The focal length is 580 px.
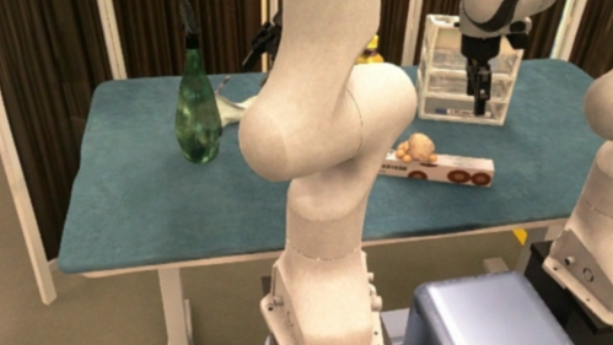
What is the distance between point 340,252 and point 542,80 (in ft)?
3.756

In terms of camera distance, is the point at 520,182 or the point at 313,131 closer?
the point at 313,131

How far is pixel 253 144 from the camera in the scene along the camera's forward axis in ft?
2.133

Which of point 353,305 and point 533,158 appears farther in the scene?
point 533,158

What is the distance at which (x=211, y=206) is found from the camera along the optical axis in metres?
1.120

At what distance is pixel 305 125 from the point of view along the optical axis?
25.25 inches

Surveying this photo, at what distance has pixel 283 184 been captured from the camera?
3.898 feet

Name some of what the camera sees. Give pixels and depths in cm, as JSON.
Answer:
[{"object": "beige plush keychain", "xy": [418, 147], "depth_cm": 117.1}, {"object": "green spray bottle", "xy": [197, 127], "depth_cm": 117.1}]

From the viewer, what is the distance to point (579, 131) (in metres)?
1.420

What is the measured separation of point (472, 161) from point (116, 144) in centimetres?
77.7

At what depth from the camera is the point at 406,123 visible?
2.469ft

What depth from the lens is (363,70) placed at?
2.374 ft

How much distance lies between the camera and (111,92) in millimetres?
1485

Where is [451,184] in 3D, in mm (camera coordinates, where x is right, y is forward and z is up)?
(308, 1211, -26)

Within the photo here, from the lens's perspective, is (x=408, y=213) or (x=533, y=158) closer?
(x=408, y=213)

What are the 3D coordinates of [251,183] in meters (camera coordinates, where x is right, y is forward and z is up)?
(-0.113, 1.187, -0.023)

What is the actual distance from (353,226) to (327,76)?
0.234 meters

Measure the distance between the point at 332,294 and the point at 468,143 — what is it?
0.696 m
